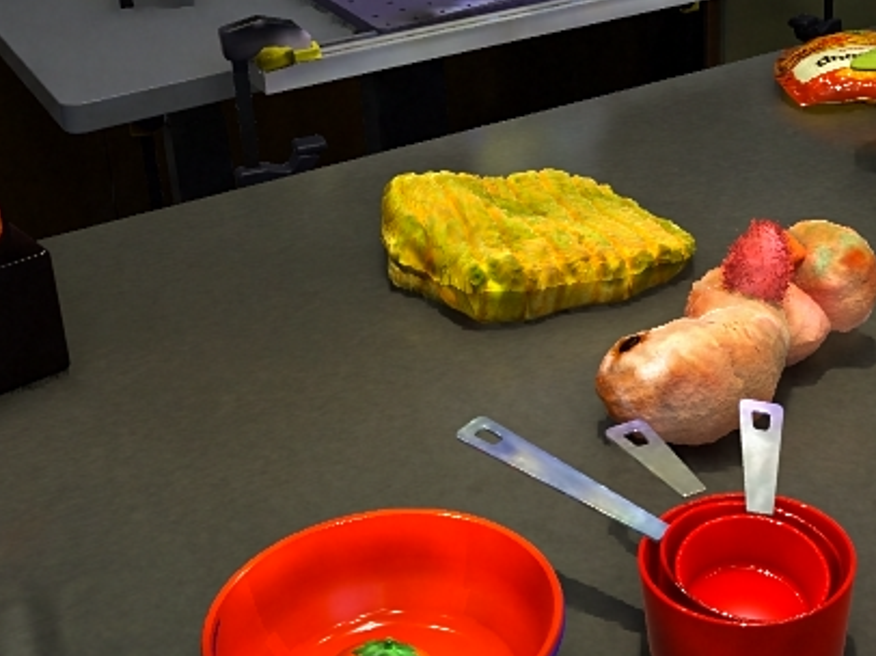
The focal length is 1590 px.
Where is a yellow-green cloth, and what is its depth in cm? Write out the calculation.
Position in the image: (428, 225)
Edges: (386, 248), (694, 242)
Size in pixels = √((694 - 386)² + (248 - 242)²) = 308 px
Real size ≈ 19.1 cm
Distance from the camera = focal length × real size / size in pixels = 1590 × 19.1 / 308 = 98.6 cm
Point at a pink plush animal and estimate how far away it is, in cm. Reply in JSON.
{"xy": [687, 385], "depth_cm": 78.1}
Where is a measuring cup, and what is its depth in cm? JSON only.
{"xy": [667, 583], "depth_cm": 64.0}
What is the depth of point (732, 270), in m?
0.848
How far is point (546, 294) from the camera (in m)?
0.938
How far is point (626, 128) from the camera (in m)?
1.236
